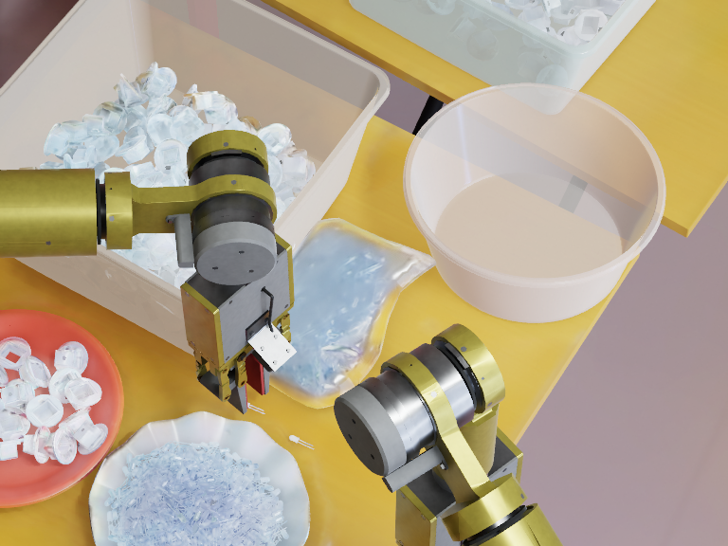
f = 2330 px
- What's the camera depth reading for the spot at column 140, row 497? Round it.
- 2.0 metres
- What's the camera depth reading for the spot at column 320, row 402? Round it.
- 2.1 metres
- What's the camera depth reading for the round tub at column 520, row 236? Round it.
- 2.2 metres
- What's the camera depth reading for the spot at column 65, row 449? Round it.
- 2.1 metres
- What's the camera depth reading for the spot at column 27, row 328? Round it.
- 2.1 metres
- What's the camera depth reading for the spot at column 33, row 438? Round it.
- 2.1 metres
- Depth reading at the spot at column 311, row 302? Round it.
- 2.1 metres
